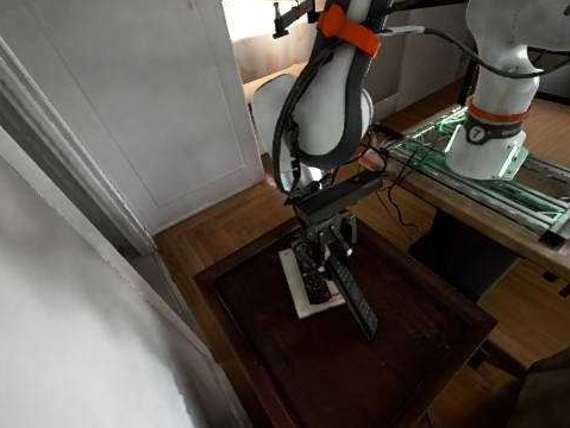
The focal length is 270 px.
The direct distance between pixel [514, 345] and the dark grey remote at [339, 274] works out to 1.06 meters.
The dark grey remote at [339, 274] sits 0.50 meters from the camera.
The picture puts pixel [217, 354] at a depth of 1.21 meters.
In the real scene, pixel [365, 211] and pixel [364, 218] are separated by 0.06 meters, point to point.
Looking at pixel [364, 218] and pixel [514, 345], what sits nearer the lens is pixel [514, 345].
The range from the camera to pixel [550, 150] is 0.75 meters.
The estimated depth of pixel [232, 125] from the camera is 1.70 meters.
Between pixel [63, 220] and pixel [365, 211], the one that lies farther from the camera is pixel [365, 211].
